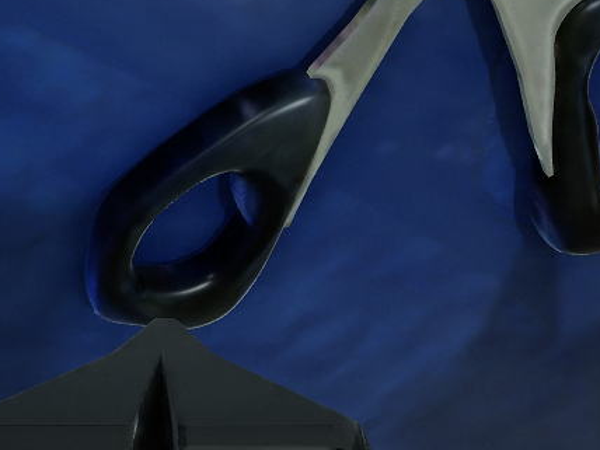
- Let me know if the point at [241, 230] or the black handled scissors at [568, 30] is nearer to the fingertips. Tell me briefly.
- Looks like the point at [241, 230].
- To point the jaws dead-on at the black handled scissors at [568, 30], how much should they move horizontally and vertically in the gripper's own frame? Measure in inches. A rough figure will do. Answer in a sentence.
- It's 3 inches right and 2 inches up in the gripper's frame.
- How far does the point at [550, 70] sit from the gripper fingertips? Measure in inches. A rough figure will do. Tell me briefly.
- Roughly 4 inches.
